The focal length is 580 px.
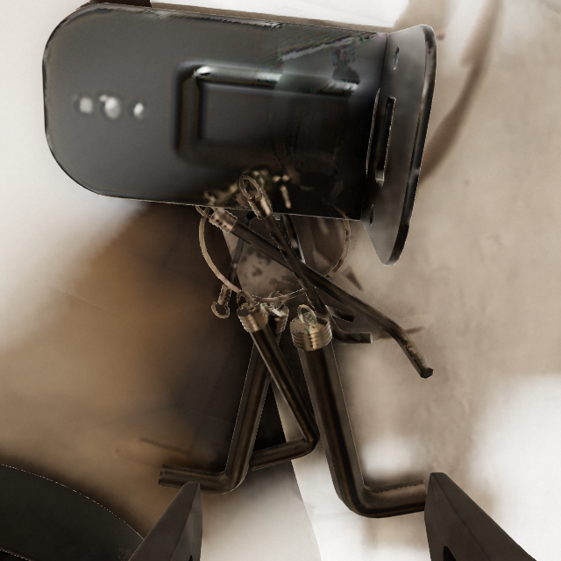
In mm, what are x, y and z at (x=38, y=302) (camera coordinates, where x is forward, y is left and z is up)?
(161, 67, -6)

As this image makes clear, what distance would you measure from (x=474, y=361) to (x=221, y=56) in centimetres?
10.8

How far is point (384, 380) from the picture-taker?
0.17m

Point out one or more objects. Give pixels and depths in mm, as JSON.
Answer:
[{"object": "black metal bracket", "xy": [207, 120], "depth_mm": 136}]

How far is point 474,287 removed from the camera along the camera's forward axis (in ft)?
0.52

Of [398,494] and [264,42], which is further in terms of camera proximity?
[398,494]

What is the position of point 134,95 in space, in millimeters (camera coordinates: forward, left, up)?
(131, 33, 41)

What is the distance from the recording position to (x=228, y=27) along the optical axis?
0.13 m

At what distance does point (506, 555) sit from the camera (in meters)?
0.10

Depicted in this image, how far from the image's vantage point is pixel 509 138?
0.14 meters

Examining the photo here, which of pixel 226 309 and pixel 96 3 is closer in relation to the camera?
pixel 96 3

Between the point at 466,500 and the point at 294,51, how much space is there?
0.328 ft

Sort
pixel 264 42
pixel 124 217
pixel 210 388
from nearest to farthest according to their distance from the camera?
pixel 264 42
pixel 124 217
pixel 210 388

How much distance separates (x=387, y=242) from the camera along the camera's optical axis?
10.6cm

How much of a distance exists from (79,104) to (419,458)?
0.14m

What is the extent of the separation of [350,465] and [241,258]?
71mm

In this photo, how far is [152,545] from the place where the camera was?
0.10 meters

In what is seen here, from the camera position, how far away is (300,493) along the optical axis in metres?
0.19
